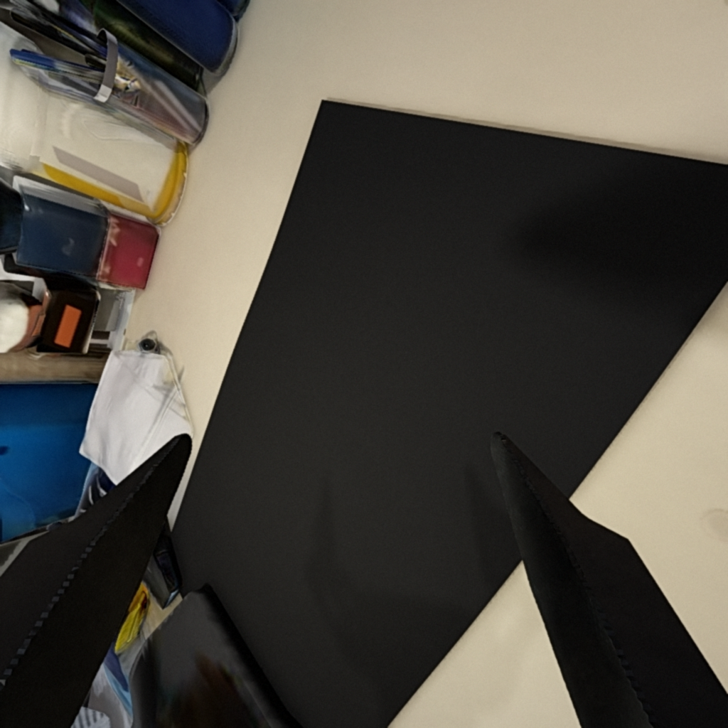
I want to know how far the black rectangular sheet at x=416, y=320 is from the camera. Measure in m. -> Measured from the camera, the black rectangular sheet at x=416, y=320 is 0.203 meters away.
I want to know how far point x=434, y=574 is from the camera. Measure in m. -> Measured from the camera, point x=434, y=574 is 0.195 meters away.
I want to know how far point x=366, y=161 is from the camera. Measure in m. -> Measured from the camera, point x=366, y=161 is 0.224 meters away.
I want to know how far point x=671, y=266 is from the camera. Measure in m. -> Measured from the camera, point x=671, y=266 is 0.133 meters away.
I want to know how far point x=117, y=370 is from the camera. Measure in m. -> Measured from the camera, point x=117, y=370 is 0.428 meters away.
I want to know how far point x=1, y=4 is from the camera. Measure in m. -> Measured from the camera, point x=1, y=4 is 0.282 meters away.
